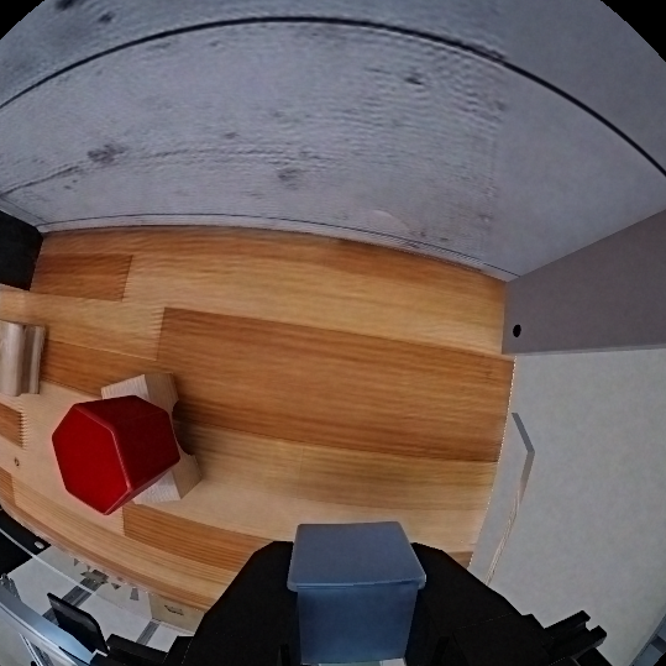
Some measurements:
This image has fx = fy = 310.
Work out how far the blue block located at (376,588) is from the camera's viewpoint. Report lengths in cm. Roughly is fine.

5 centimeters.

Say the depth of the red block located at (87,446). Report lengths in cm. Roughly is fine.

8 centimeters.

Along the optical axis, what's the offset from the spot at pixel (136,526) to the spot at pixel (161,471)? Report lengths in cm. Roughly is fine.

-4 centimeters.

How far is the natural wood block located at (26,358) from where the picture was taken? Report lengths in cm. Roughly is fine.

14 centimeters.

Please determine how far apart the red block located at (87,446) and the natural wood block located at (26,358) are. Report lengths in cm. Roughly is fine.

14 centimeters.

